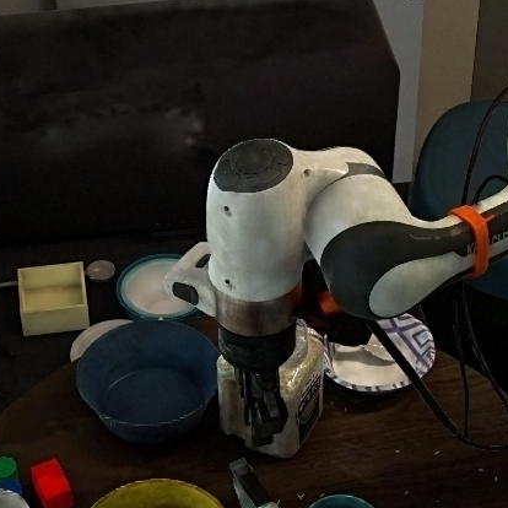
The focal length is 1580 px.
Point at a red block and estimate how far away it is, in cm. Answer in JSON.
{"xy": [57, 502], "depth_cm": 180.3}
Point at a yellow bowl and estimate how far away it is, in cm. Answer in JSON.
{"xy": [190, 506], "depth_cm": 177.2}
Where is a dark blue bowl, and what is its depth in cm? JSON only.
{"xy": [124, 376], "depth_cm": 197.0}
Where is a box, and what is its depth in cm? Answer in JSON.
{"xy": [39, 304], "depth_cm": 304.3}
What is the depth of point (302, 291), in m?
1.525
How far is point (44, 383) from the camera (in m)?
1.963
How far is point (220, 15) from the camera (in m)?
3.074
